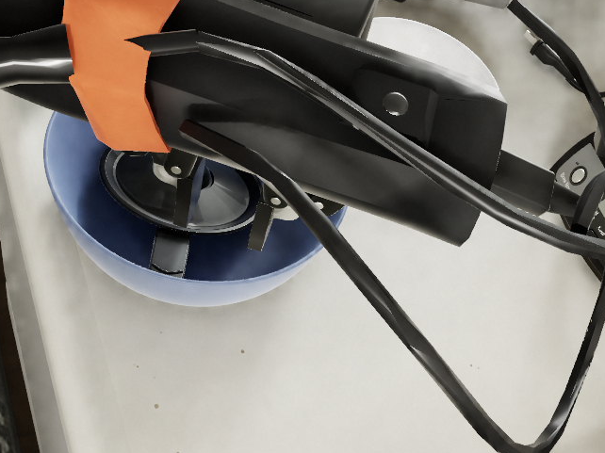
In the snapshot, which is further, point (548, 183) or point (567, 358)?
point (567, 358)

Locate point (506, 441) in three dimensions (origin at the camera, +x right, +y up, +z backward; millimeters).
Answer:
(48, -50, -188)

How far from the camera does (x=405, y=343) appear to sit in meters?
0.172

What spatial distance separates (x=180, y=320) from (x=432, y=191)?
302mm

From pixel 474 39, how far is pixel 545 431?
0.531m

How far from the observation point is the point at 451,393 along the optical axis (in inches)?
6.93

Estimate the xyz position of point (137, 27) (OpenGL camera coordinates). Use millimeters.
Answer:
(-38, 46, -195)

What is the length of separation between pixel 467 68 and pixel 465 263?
0.170 m

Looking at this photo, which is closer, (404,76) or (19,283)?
(404,76)

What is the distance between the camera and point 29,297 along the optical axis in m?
0.792

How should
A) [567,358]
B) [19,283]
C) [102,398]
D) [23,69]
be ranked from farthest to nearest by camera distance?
1. [19,283]
2. [567,358]
3. [102,398]
4. [23,69]

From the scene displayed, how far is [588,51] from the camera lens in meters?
0.727

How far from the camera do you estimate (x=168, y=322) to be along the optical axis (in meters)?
0.478

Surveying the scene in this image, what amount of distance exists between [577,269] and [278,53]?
42.3cm

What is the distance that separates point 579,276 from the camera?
56.8cm

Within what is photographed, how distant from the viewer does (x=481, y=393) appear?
0.495 m

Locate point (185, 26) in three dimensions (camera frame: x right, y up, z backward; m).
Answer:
(-0.029, 0.049, -0.206)

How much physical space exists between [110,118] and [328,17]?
0.066m

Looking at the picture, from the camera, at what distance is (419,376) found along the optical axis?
1.616ft

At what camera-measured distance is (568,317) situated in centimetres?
54.4

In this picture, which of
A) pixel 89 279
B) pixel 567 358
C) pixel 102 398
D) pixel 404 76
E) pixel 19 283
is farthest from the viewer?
pixel 19 283

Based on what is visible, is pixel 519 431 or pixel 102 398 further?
pixel 519 431

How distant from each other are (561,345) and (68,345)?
0.306 meters
